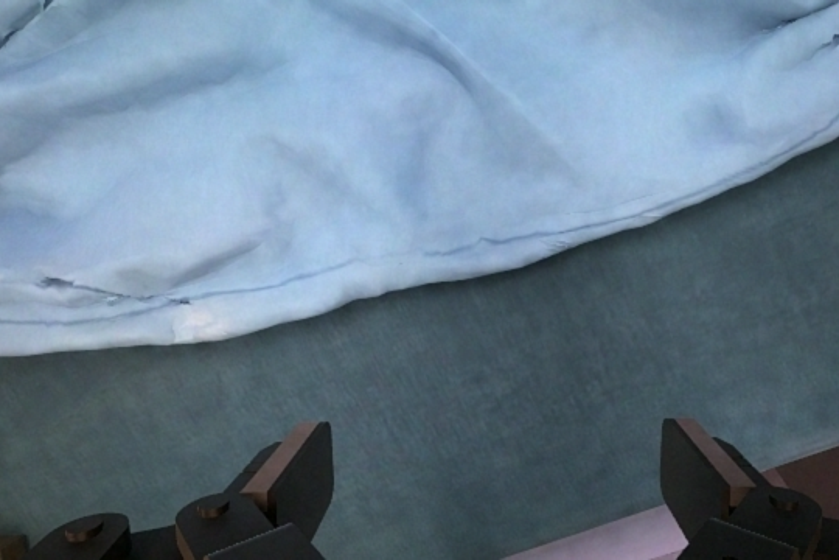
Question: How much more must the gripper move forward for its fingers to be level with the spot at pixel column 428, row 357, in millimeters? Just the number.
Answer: 120

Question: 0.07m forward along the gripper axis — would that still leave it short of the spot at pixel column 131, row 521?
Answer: yes

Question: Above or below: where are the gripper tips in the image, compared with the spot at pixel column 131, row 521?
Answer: above

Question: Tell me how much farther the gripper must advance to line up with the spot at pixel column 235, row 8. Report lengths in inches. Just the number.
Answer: 4.2

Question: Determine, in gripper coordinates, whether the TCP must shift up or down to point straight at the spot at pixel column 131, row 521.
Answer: down

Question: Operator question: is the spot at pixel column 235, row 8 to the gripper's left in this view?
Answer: yes

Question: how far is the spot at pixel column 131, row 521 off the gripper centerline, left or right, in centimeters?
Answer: left by 20.3

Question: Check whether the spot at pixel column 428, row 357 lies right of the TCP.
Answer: no

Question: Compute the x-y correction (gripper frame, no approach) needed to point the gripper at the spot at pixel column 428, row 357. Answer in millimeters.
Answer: left by 32; down by 10

